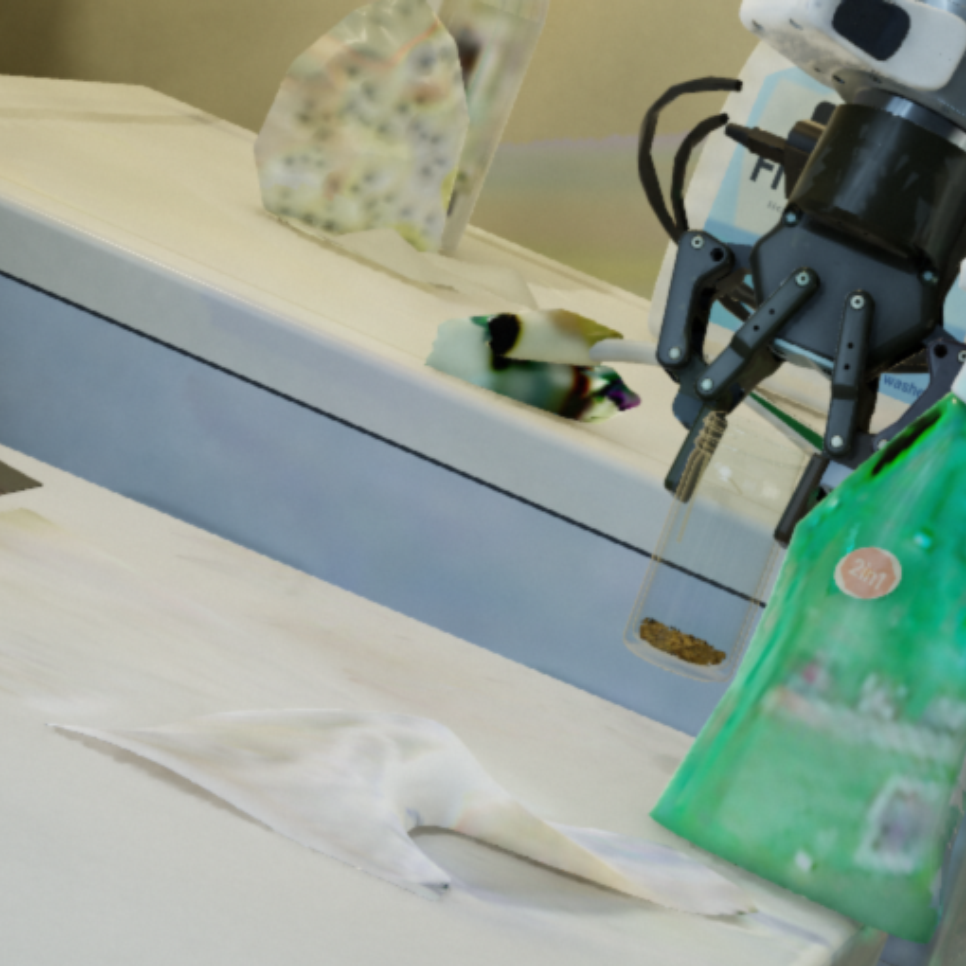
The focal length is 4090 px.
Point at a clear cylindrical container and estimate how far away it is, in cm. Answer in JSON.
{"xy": [711, 612], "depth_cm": 162.2}
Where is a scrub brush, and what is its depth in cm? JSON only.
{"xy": [546, 379], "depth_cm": 185.7}
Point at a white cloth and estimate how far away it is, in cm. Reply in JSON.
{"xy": [311, 788], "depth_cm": 136.9}
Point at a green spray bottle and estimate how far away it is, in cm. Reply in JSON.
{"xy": [887, 629], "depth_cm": 150.5}
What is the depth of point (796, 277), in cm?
164.1
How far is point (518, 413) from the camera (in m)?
1.823
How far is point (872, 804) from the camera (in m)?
1.501
